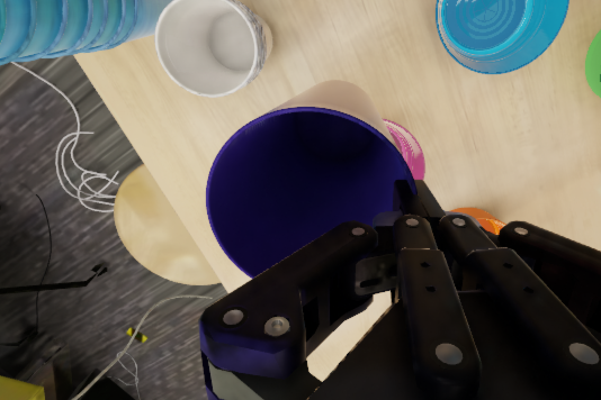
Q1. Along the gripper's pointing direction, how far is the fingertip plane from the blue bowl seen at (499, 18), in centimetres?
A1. Still 26.0 centimetres.

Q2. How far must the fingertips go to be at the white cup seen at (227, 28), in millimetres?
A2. I'd put it at 286 millimetres.

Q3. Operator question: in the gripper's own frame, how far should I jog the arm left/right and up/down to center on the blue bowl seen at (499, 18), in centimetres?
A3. You'd move 13.8 centimetres to the right and 7.7 centimetres up.

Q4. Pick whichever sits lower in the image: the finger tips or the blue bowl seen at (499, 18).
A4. The finger tips are lower in the image.

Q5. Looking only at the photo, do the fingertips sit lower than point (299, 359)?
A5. No.

